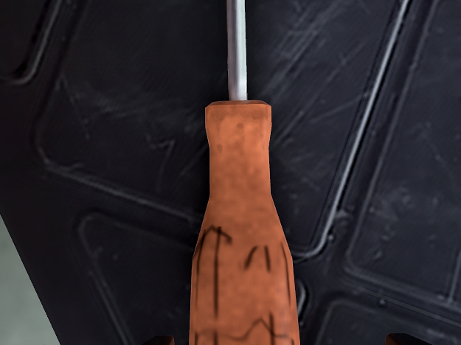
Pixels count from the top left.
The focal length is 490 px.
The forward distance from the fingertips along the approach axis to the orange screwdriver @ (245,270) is 24mm.
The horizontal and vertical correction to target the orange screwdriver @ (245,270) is 7mm to the left and 12mm up.
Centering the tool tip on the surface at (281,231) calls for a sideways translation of 3mm to the right.
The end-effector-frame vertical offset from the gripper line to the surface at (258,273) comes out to 11mm up.
